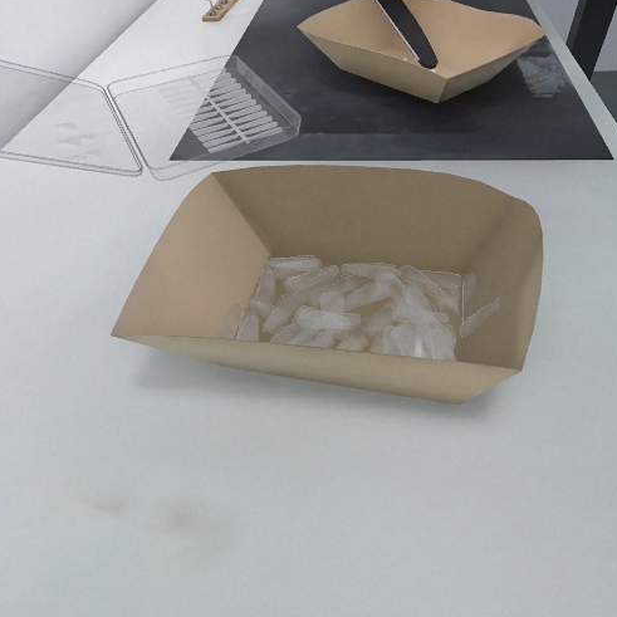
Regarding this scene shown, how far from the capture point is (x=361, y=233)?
282 millimetres

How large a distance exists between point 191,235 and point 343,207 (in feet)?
0.290

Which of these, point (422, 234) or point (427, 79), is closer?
point (422, 234)

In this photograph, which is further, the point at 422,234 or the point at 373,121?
the point at 373,121

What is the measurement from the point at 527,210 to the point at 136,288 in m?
0.188

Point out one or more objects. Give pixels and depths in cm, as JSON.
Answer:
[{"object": "clear plastic case", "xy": [81, 117], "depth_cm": 39.8}, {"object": "tan paper tray", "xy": [381, 50], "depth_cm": 50.8}, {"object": "open cardboard box", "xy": [283, 205], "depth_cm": 28.5}]

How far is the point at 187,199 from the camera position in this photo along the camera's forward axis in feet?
0.838

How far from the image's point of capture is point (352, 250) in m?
0.285

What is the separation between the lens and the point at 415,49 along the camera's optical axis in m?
0.468

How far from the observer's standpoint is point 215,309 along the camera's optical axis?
24.7 centimetres

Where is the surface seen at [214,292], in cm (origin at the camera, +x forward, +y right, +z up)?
(24.9, -4.8, 0.8)

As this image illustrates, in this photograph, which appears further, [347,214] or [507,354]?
[347,214]

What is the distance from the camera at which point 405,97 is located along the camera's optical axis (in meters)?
0.438

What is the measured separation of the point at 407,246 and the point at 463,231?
1.21 inches

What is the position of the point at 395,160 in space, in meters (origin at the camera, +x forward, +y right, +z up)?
(0.366, 0.064, 0.110)

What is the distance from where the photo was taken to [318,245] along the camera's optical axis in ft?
0.945

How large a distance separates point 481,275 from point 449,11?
1.172 ft

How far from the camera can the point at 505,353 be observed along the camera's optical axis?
19.7cm
